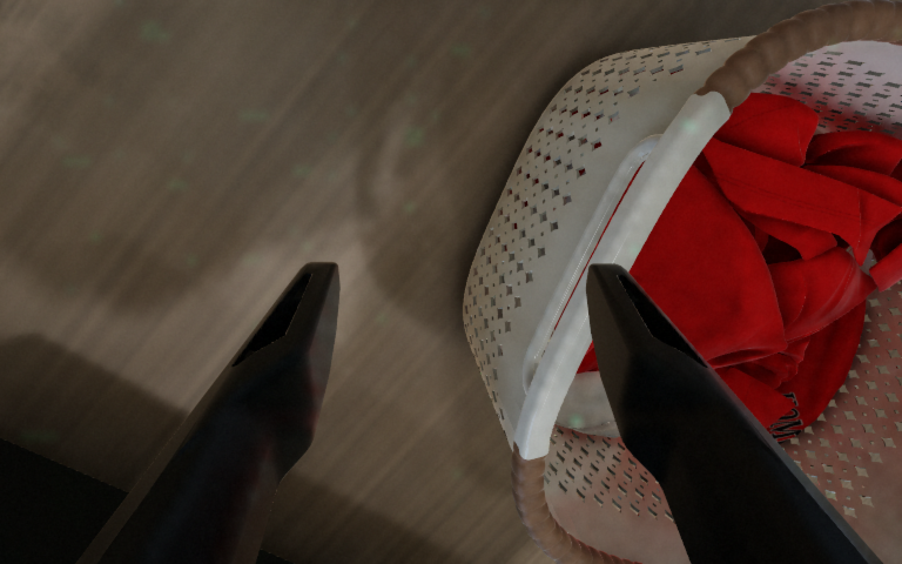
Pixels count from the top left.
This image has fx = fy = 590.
the point at [452, 350] depth along approach from the gripper tips: 17.7 cm
the point at [632, 503] lateral displacement from the fingertips: 9.0 cm to the right
required lateral move for the point at [739, 20]: right
forward gap from fingertips along the approach axis to the point at [739, 20]: 25.7 cm
